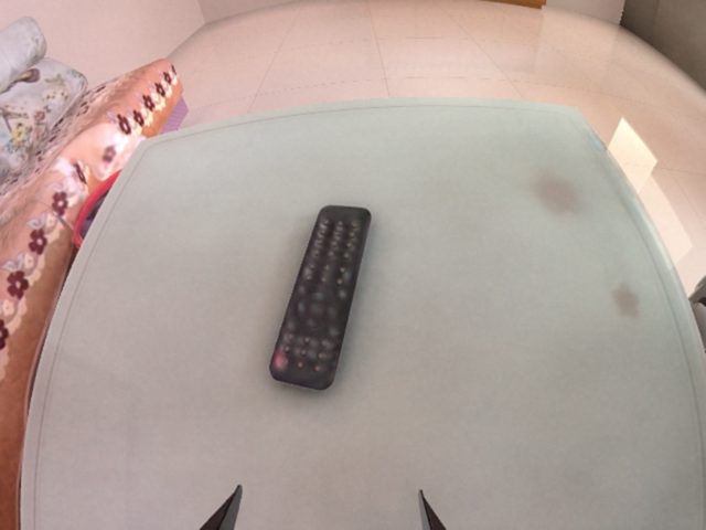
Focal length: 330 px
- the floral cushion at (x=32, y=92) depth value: 67.9 centimetres
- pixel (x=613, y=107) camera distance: 113.2 centimetres
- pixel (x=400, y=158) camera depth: 33.0 centimetres
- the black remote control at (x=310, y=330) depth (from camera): 21.8 centimetres
